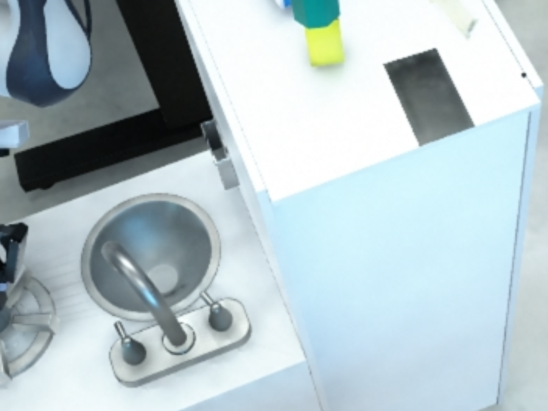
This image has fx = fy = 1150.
Input: Would you say the spot at column 516, row 2 lies more than 4 ft from where the camera is? (yes/no)
Output: yes
Input: the depth at the yellow block at column 327, row 49?
Output: about 3.1 ft
Input: Which is further into the scene, the spot at column 463, row 332 or the spot at column 469, row 397?
Output: the spot at column 469, row 397
Input: What's the range from the camera to the spot at column 131, row 237?
Output: about 4.6 ft
Input: Distance between the yellow block at column 327, row 49 and the spot at column 131, row 237 please
Output: about 1.7 ft
Input: Depth estimate for the spot at column 154, row 343, please.
Output: about 4.2 ft
